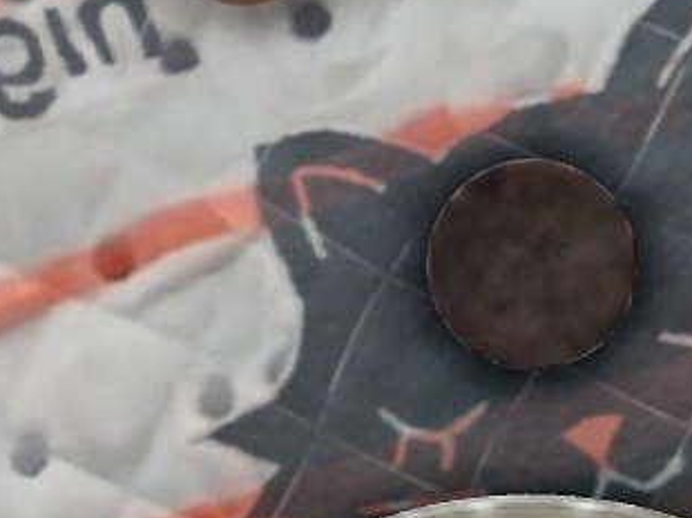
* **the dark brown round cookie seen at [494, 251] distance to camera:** 32.7 centimeters
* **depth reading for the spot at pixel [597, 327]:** 32.5 centimeters
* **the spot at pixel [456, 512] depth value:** 31.0 centimeters
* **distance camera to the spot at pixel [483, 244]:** 32.6 centimeters
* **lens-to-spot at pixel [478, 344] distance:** 32.7 centimeters
